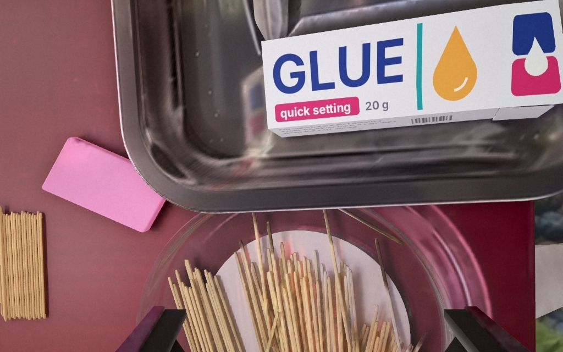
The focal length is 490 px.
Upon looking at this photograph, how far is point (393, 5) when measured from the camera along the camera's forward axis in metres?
0.22

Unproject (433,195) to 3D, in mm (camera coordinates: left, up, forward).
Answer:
(-62, -8, 201)

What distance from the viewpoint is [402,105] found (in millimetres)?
198

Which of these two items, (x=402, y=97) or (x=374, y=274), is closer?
(x=402, y=97)

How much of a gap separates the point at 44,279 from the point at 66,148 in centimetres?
7.2

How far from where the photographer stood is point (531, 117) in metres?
0.21

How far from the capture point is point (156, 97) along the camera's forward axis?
0.23 meters

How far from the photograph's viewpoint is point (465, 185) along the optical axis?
0.652 feet

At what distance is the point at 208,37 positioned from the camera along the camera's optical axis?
0.758ft

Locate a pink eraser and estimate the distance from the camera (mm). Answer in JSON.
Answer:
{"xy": [109, 185], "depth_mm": 242}

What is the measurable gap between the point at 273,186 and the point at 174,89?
68mm

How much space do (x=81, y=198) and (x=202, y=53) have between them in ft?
0.31

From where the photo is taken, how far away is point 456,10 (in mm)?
212

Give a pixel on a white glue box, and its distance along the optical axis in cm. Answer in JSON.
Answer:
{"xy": [448, 64], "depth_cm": 19.4}

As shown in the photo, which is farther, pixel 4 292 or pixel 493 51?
pixel 4 292

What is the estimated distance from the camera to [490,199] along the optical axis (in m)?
0.20

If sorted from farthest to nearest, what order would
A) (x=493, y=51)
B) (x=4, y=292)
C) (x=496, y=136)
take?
(x=4, y=292), (x=496, y=136), (x=493, y=51)

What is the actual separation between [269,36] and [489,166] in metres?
0.11

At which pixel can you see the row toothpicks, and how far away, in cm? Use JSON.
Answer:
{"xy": [24, 245], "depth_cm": 25.8}

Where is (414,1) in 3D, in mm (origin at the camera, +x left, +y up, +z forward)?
(-58, 76, 215)
